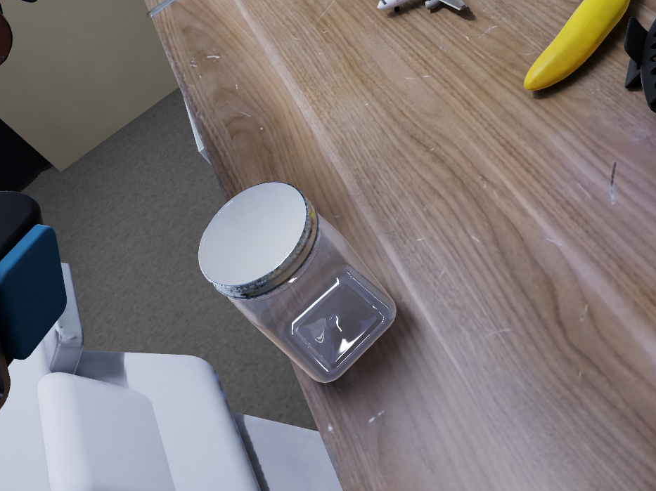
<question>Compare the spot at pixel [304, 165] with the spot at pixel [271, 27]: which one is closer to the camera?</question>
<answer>The spot at pixel [304, 165].</answer>
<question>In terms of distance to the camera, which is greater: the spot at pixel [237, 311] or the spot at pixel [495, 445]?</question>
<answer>The spot at pixel [237, 311].</answer>
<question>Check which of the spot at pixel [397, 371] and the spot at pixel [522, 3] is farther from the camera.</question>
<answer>The spot at pixel [522, 3].</answer>
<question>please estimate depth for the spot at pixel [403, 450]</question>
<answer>51.0 cm.</answer>
